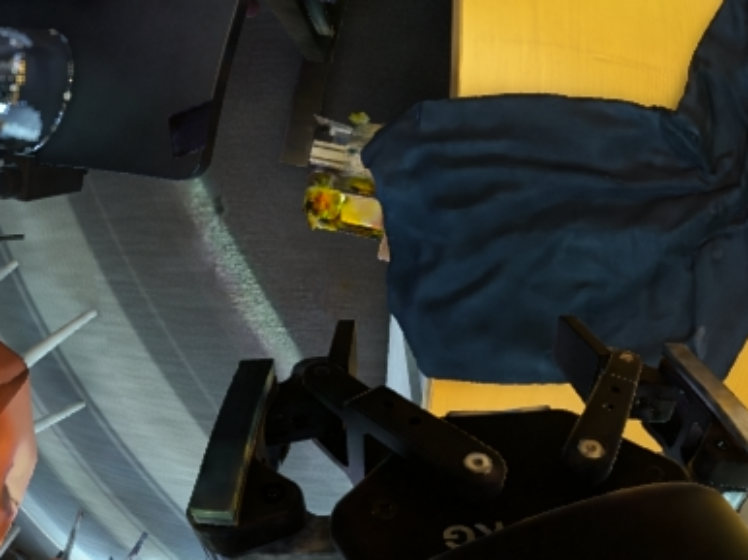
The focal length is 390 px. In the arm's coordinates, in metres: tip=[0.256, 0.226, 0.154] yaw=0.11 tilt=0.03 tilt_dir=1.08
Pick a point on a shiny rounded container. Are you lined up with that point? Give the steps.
Shiny rounded container: pixel (30, 92)
Spot straight below the gripper: (431, 276)
Error right in the image ≈ -0.238 m
Error up in the image ≈ 0.141 m
Image right, in the arm's axes = (cos(yaw), sin(yaw)) = (cos(0.11), sin(0.11)) = (0.994, 0.110)
Image up, in the arm's axes = (-sin(yaw), cos(yaw)) = (-0.110, 0.994)
Move = error right * image right + error up * image up = -0.238 * (0.994, 0.110) + 0.141 * (-0.110, 0.994) = (-0.252, 0.114) m
Target = tip + move = (0.256, 0.226) + (-0.252, 0.114) = (0.004, 0.340) m
Distance to move = sqrt((-0.252)^2 + 0.114^2) = 0.277 m
Lined up (within 0.02 m)? 0.277 >= 0.02, so no
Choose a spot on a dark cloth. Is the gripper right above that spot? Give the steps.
Dark cloth: pixel (700, 266)
Spot straight below the gripper: (431, 276)
Error right in the image ≈ 0.232 m
Error up in the image ≈ 0.009 m
Image right, in the arm's axes = (cos(yaw), sin(yaw)) = (cos(0.11), sin(0.11)) = (0.994, 0.110)
Image up, in the arm's axes = (-sin(yaw), cos(yaw)) = (-0.110, 0.994)
Move = error right * image right + error up * image up = 0.232 * (0.994, 0.110) + 0.009 * (-0.110, 0.994) = (0.230, 0.034) m
Target = tip + move = (0.256, 0.226) + (0.230, 0.034) = (0.486, 0.260) m
Distance to move = sqrt(0.230^2 + 0.034^2) = 0.232 m
Lined up (within 0.02 m)? 0.232 >= 0.02, so no
